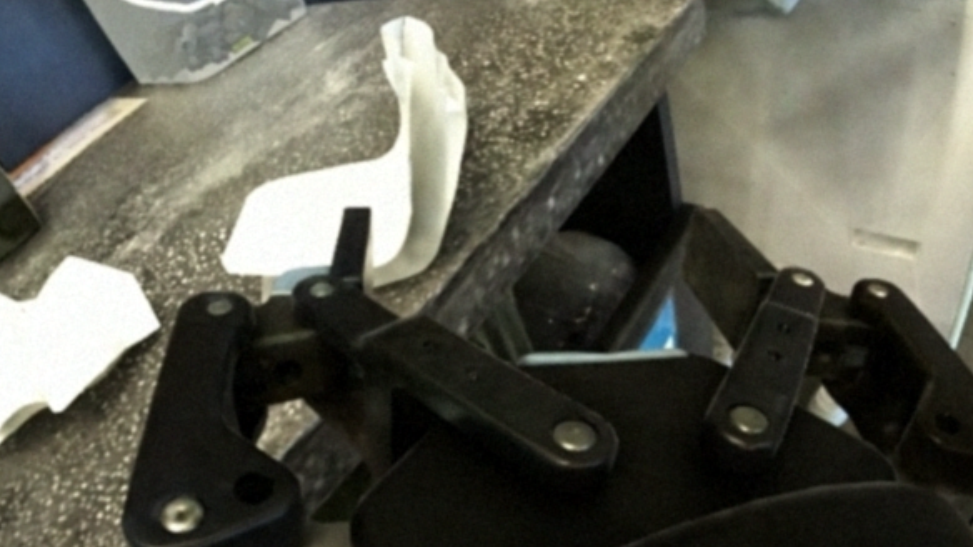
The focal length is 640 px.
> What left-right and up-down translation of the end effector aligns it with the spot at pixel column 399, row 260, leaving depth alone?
37 mm to the left, 51 mm down.
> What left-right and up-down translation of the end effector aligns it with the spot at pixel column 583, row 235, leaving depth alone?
114 mm to the right, 164 mm down.
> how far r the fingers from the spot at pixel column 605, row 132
Approx. 153 mm.
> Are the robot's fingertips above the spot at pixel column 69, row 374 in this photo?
Yes.
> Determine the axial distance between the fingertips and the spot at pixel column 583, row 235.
Approx. 303 mm.
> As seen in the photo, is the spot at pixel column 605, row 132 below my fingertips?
No.
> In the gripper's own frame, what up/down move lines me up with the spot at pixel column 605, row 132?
19 mm down.
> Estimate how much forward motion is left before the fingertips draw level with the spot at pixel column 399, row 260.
Approx. 67 mm.
